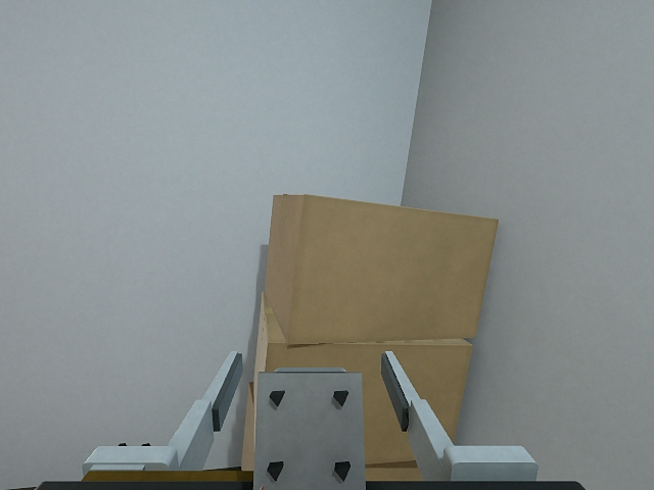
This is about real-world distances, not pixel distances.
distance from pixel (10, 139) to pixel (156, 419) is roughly 1034 mm
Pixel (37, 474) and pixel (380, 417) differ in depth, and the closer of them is pixel (380, 417).
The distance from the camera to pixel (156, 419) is 1059 mm.
